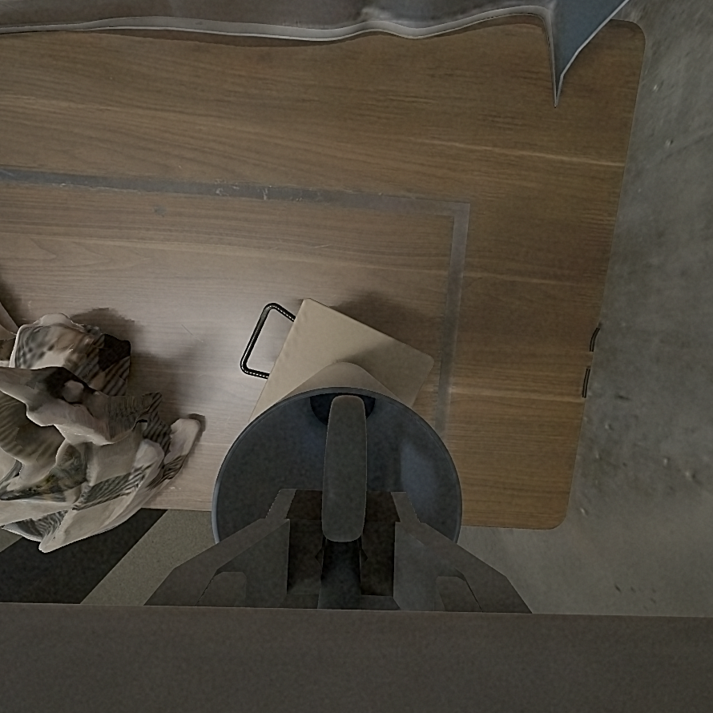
The camera depth at the surface at x=710, y=165 is 27.2 centimetres.
The actual distance between the surface at x=710, y=165 and the surface at x=437, y=554 is close to 50.1 centimetres.
The distance separating the surface at x=396, y=326 and the surface at x=596, y=482 is roughly 37.4 centimetres.
Depth comparison of the surface at x=437, y=554 and the surface at x=439, y=497: the farther is the surface at x=439, y=497.
When the surface at x=358, y=389 and the surface at x=596, y=482 are compared by distance to the camera, the closer is the surface at x=358, y=389.
The Euclidean distance from the surface at x=358, y=389 to the surface at x=439, y=497 measures 6.1 centimetres.
The distance from the camera to the surface at x=685, y=594 is 29.6 centimetres.
